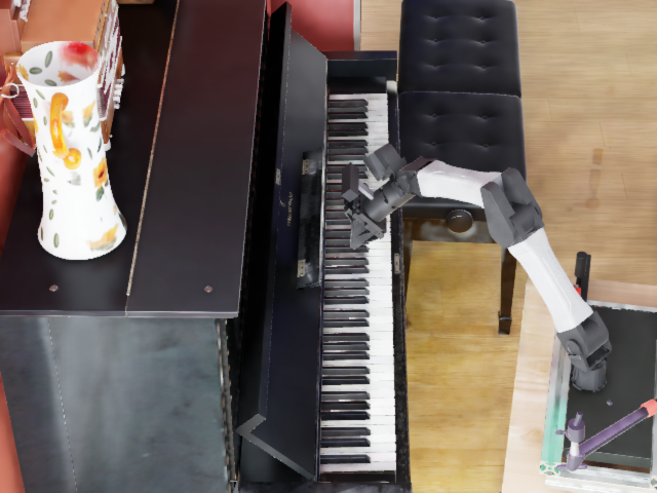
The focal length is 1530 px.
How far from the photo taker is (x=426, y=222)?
399.5cm

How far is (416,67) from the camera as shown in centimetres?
438.5

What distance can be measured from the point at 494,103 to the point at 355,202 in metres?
1.18

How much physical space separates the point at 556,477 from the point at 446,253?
168.1 cm

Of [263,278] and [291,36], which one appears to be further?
[291,36]

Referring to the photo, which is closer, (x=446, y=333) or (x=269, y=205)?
(x=269, y=205)

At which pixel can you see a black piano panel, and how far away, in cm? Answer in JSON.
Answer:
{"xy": [293, 248], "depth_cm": 317.7}

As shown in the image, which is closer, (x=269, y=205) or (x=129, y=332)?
(x=129, y=332)

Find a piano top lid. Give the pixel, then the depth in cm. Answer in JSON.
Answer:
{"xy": [213, 146], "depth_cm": 272.4}

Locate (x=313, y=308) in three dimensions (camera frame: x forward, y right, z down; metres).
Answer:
(3.102, -0.030, 0.126)

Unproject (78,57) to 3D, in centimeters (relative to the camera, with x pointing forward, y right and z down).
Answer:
(238.3, -38.9, -29.4)

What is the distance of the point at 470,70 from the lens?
4.37 meters

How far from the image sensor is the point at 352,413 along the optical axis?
297.5cm

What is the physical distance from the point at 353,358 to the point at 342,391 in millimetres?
106

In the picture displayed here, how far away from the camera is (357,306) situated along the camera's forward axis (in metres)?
3.22

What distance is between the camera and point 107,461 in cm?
264.7

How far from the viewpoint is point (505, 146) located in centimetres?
409.2

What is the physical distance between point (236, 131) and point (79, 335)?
51.8cm

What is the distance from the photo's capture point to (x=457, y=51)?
14.568 ft

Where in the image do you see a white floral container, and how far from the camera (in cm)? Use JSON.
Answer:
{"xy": [71, 140], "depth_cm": 236.4}
